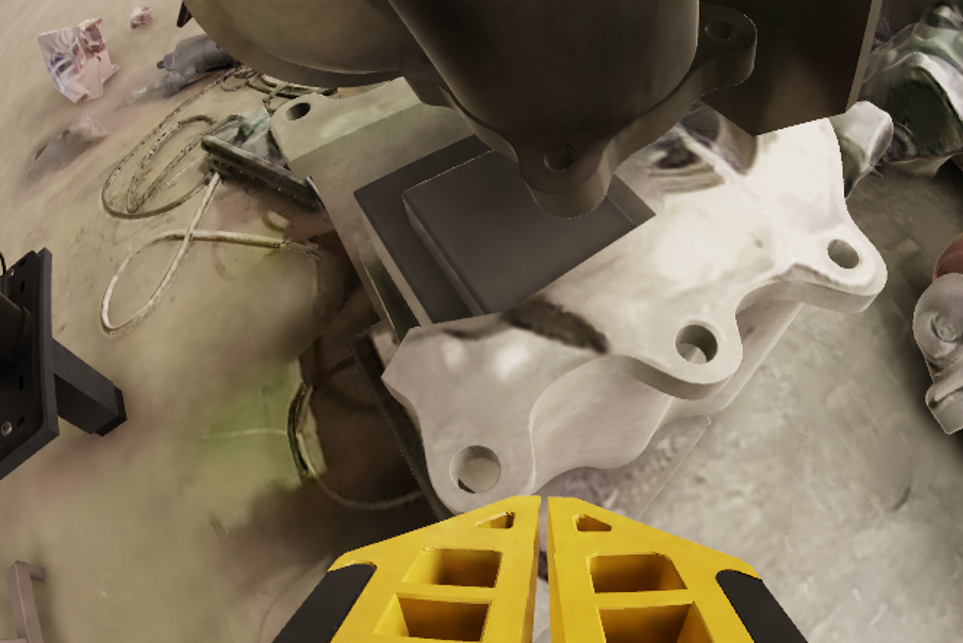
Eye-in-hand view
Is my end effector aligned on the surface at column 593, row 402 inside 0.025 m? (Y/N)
N

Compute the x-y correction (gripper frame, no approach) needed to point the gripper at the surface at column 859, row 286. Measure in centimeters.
10.7 to the right and 1.2 up

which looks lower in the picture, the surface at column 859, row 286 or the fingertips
the fingertips

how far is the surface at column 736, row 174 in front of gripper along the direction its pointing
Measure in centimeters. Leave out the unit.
12.8

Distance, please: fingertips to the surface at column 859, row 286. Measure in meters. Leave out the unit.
0.139

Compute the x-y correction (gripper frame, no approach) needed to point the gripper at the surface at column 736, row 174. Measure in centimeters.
7.1 to the right and 3.8 up

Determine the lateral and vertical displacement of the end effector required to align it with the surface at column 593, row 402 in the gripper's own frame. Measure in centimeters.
1.9 to the right and 4.1 down

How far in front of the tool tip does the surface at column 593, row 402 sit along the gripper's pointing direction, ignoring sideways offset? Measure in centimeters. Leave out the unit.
9.5

